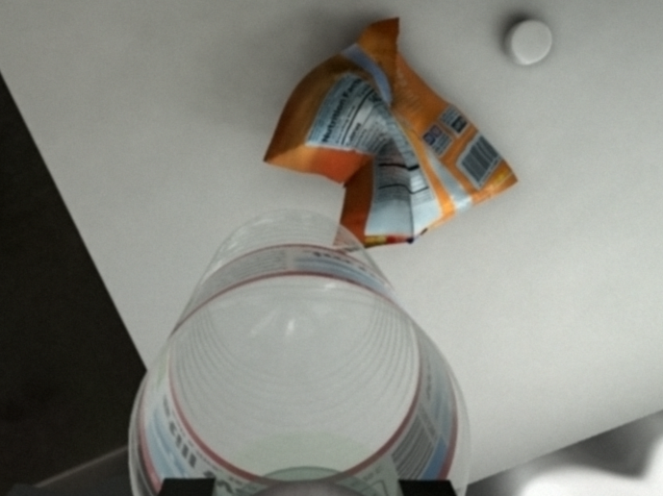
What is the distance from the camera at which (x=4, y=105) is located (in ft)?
3.823

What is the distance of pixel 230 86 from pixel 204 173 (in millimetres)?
59

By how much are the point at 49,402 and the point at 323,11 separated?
1034 mm

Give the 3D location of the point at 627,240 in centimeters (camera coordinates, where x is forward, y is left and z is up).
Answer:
(51.1, -20.6, 0.5)

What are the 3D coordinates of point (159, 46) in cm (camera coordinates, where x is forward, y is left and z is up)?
(46.2, 11.2, 13.1)

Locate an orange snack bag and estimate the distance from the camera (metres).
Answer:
[388, 147], 0.435 metres

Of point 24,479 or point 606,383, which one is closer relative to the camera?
point 606,383

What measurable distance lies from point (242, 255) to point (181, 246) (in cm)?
32.3

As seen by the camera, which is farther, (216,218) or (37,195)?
(37,195)

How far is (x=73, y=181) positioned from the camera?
47.2cm

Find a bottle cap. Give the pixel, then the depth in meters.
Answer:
[522,39], 0.469 meters

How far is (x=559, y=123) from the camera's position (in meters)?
0.493

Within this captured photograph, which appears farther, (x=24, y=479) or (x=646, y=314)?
(x=24, y=479)

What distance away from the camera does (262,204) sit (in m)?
0.485

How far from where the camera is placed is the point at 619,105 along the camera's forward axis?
19.45 inches

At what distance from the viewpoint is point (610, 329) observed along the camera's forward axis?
52.1 cm

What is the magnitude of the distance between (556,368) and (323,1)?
0.996 ft

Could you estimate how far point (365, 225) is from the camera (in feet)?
1.444

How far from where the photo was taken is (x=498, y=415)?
0.525 meters
